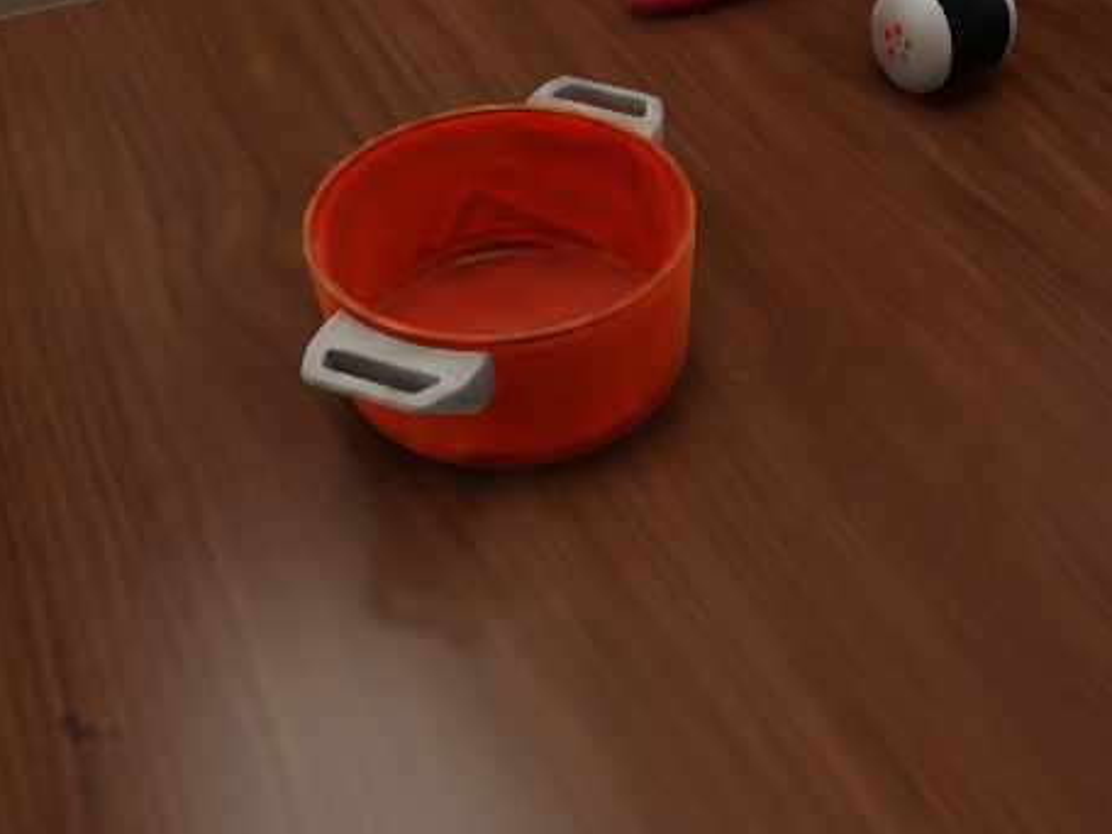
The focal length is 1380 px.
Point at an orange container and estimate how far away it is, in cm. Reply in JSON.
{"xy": [574, 230], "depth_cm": 35.3}
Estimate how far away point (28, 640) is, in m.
0.269
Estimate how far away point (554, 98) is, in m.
0.340
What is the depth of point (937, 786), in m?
0.252
